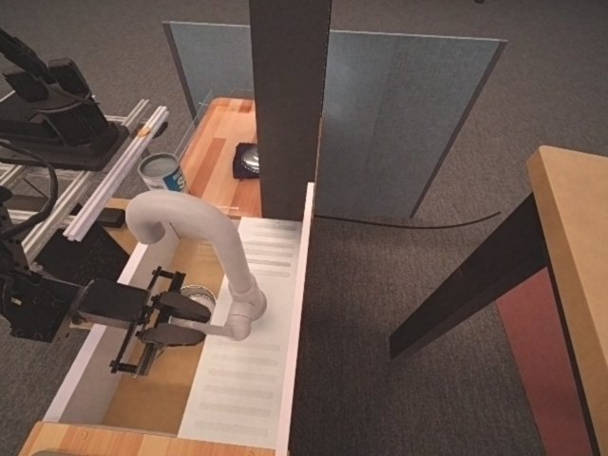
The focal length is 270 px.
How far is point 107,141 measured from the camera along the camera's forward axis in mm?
568

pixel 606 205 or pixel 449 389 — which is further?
pixel 449 389

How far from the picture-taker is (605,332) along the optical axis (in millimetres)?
195

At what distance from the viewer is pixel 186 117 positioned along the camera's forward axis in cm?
156.8

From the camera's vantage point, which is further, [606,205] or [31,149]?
[31,149]

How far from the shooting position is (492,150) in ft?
4.803

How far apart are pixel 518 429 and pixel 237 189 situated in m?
0.975

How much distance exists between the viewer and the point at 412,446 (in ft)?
2.358

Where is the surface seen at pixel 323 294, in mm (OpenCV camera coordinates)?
(68, 235, 959)

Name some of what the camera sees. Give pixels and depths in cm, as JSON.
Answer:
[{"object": "tap lever", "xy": [241, 323], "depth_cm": 32.4}, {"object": "tap spout", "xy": [137, 217], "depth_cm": 22.6}, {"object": "folded purple cloth", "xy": [238, 166], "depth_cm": 55.4}]

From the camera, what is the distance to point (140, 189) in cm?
123.0

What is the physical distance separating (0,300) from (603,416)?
0.430 meters

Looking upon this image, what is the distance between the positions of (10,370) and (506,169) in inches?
82.27

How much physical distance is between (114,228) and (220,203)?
0.610 m

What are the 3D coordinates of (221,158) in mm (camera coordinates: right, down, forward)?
(-175, -149, 582)

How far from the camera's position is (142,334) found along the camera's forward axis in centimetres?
25.0

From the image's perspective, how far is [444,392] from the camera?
0.794 meters

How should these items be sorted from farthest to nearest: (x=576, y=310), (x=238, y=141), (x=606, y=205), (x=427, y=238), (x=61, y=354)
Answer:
(x=427, y=238) → (x=61, y=354) → (x=238, y=141) → (x=606, y=205) → (x=576, y=310)
